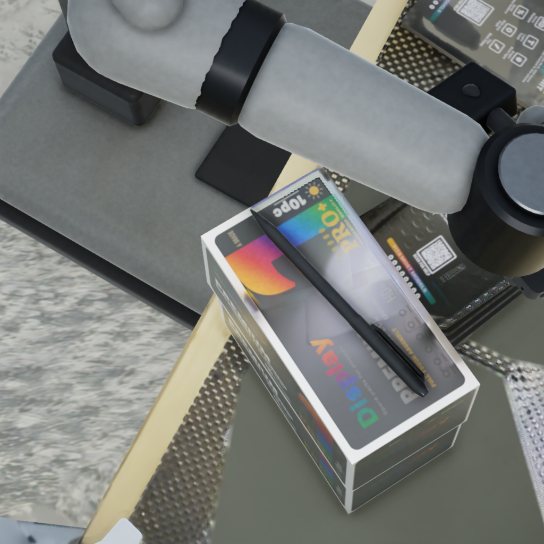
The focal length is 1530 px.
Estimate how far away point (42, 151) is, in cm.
195.1
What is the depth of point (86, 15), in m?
0.76
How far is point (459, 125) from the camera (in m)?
0.77
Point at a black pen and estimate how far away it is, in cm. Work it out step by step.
Position in the image: (374, 337)
Edge pixels: (257, 213), (428, 393)
Apparent size = √((428 - 257)² + (393 - 213)²) = 248 px
Real size ≈ 16.9 cm
Depth = focal length × real size / apparent size = 1530 × 16.9 / 248 = 104.3 cm
